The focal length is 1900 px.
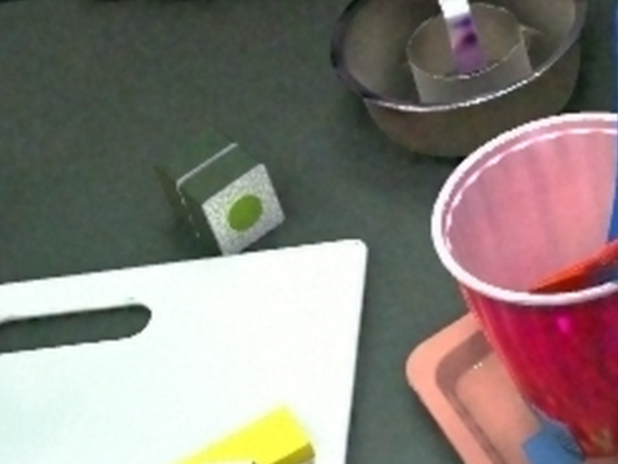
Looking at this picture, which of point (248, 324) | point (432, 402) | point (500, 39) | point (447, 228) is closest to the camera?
point (447, 228)

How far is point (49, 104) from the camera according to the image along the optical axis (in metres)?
1.004

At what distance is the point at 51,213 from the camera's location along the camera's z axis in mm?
938

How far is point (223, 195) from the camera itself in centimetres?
85.7

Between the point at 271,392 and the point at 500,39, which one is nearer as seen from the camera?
the point at 271,392

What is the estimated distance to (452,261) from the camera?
670mm

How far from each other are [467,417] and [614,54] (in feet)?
0.771

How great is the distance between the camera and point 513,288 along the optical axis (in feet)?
2.426

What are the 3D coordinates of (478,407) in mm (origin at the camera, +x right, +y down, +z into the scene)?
(69, 71, 767)

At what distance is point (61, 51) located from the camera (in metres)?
1.036

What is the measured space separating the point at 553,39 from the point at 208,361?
0.239m

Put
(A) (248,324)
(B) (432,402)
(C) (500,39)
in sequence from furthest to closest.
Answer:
1. (C) (500,39)
2. (A) (248,324)
3. (B) (432,402)

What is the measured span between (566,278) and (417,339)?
0.178 m

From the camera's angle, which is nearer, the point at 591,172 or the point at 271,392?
the point at 591,172

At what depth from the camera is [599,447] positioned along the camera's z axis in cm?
71.5

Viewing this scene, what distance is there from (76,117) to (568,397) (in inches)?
15.26

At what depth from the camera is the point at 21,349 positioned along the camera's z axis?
87.2 cm

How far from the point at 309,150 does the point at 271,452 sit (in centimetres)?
20.3

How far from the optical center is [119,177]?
3.095ft

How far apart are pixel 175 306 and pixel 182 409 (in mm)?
64

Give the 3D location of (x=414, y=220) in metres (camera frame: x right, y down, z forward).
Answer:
(0.048, -0.005, 0.862)

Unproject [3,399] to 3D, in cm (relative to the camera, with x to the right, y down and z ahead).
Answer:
(-13.3, 7.3, 84.1)

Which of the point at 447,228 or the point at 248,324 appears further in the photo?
the point at 248,324
